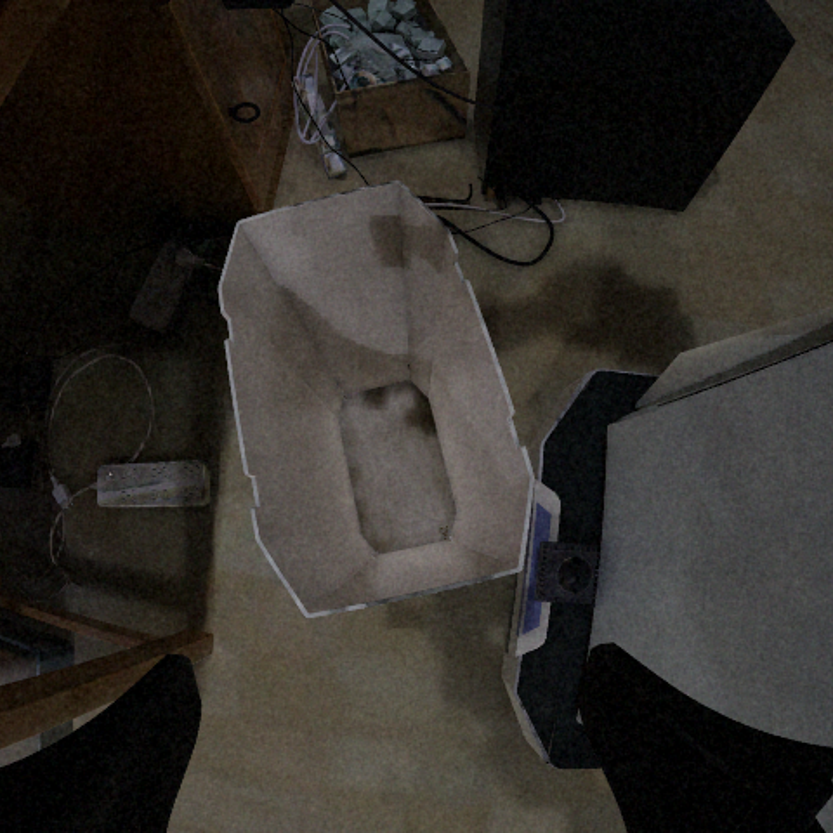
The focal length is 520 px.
Q1. I'm wondering whether the white bin at (313, 346) is less wide than 30 centimeters.
A1. yes

Q2. Depth check: which is nearer the camera, the white power strip at (163, 490) or the white bin at (313, 346)?
A2. white bin

Q3. What is the depth value of the black power adapter at (18, 467) (cm)? No need to be exact. Leave out the unit.
A3. 85

